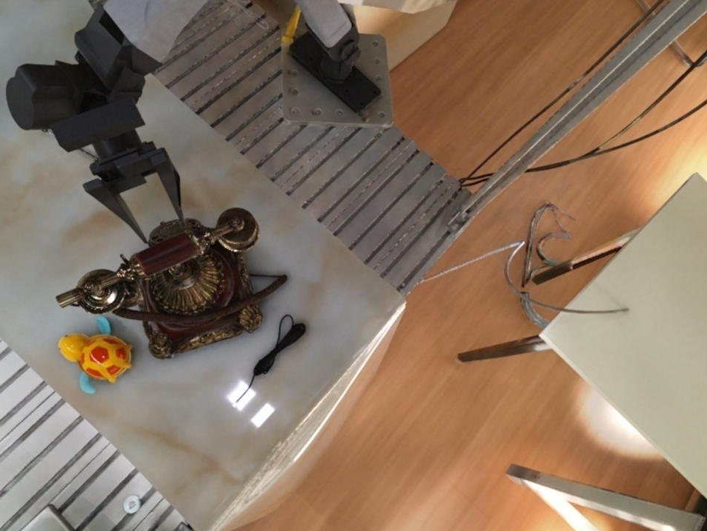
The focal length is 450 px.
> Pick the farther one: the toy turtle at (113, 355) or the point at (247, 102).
the point at (247, 102)
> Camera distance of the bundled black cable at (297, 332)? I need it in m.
roughly 0.776 m
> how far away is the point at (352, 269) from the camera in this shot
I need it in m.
roughly 0.848 m
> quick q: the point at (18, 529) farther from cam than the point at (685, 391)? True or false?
false
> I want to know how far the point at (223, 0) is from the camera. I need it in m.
roughly 0.968 m
